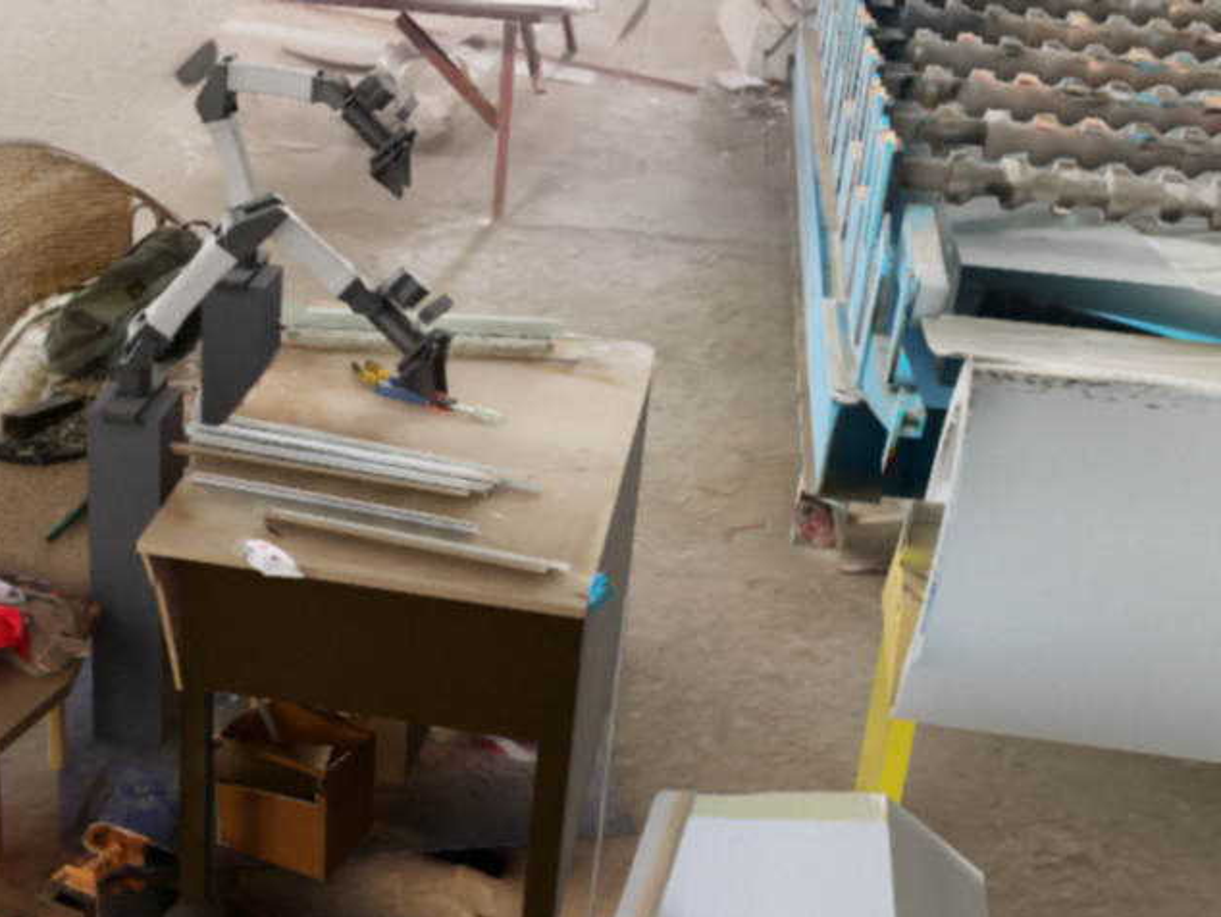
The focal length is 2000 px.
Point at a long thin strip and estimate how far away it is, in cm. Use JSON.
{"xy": [328, 526], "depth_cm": 326.2}
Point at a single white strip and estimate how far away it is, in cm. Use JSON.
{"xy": [399, 513], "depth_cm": 332.6}
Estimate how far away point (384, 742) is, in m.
3.833
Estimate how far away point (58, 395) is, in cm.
456.6
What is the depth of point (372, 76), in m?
4.063
